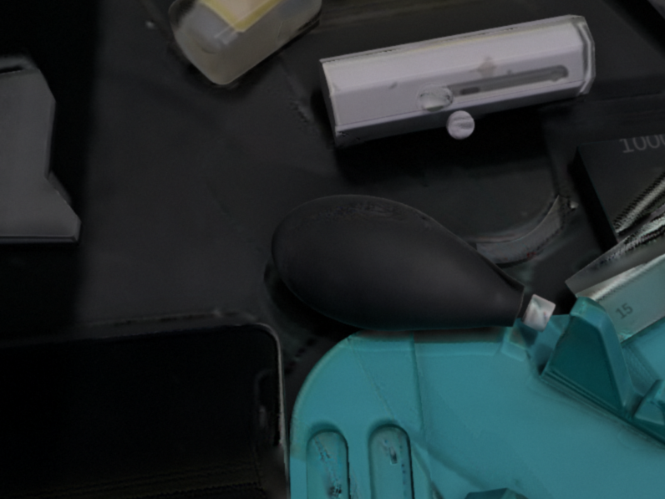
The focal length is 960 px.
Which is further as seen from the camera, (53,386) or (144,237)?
(144,237)

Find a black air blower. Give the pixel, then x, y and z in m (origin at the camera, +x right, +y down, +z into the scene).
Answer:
[375, 264], at (0.013, 0.005, 0.294)

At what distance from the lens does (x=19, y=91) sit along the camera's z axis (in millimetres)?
376

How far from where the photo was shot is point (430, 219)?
1.007 feet

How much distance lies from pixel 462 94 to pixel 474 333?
89 millimetres

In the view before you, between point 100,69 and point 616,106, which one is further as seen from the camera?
point 100,69

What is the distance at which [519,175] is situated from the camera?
35.2 cm

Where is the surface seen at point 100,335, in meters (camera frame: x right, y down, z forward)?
(-0.080, 0.030, 0.332)

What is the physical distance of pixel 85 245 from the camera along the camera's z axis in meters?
0.350

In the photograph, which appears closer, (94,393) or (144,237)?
(94,393)

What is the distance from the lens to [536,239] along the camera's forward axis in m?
0.336

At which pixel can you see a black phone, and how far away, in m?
[147, 409], 0.309 m

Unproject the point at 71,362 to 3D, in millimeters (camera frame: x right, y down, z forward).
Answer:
(-86, 37, 319)

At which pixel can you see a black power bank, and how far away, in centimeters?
[614, 190], 33.1 centimeters

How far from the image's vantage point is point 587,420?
0.301m

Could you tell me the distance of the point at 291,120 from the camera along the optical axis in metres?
0.371

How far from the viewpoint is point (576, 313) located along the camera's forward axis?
27.6cm

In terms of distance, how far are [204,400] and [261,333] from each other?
0.029 metres

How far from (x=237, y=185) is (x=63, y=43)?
0.344 feet

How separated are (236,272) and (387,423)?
0.080m
